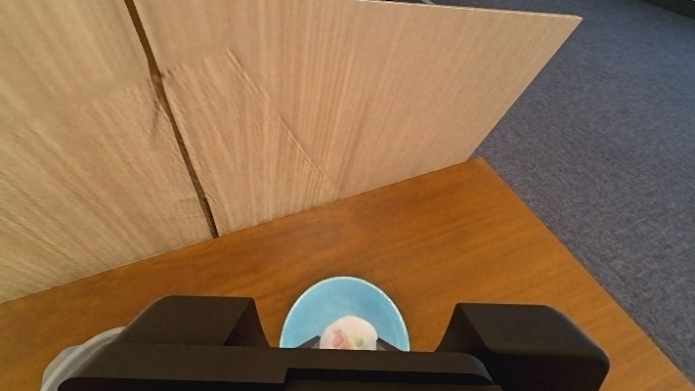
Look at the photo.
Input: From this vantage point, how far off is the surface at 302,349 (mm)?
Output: 36
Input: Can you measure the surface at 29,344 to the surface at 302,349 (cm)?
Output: 26.2
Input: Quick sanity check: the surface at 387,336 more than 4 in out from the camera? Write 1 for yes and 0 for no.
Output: 1
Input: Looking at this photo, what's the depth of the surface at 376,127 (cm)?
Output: 17.5
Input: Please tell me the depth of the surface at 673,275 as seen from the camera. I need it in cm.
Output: 90.1
